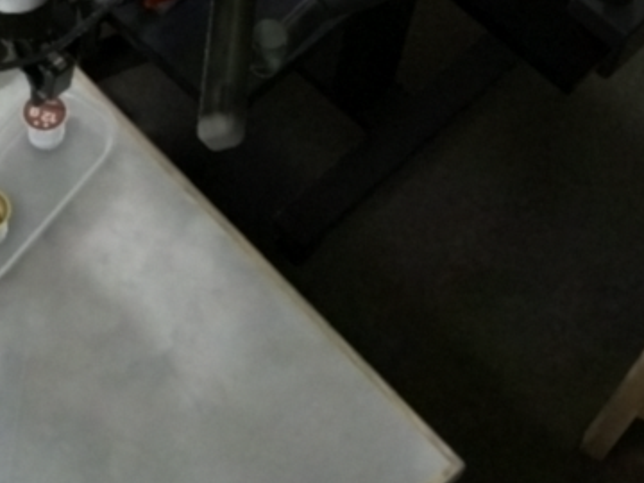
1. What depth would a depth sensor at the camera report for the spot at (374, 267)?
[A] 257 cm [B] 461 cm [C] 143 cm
[A]
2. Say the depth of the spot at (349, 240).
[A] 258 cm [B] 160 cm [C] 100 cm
[A]
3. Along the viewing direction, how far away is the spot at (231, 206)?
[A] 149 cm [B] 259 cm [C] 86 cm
[B]
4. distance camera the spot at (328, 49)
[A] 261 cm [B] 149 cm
[A]
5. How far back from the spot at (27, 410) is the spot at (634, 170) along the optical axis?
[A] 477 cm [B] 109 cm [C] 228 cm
[B]
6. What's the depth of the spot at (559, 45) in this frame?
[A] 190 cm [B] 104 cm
[A]
